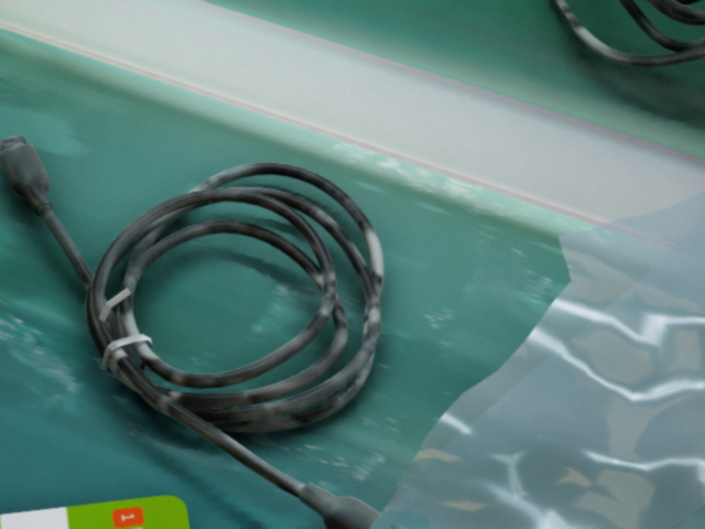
Looking through the camera, the coiled dark grey cable at (120, 326) is about 53.1 centimetres away.
The camera depth at the loose dark grey coil at (693, 50) is 60.8 centimetres.
The distance separating the spot at (440, 104) and the spot at (169, 312) is roughly 12.3 centimetres.
The z-distance from the camera to the spot at (329, 66) is 62.8 centimetres.
